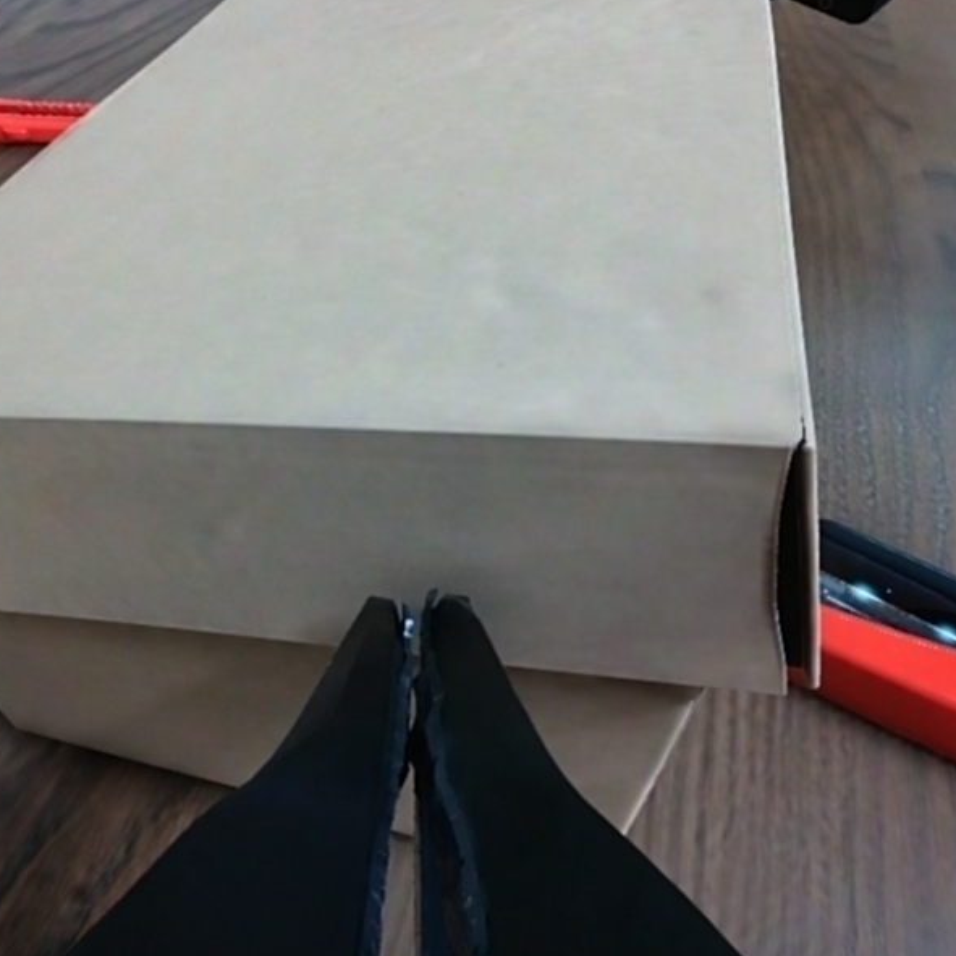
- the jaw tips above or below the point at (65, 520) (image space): below
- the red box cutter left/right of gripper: left
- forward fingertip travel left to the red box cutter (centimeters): 31.7
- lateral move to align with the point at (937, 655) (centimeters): 11.5 to the right
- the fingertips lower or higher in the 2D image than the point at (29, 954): higher
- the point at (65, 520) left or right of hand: left
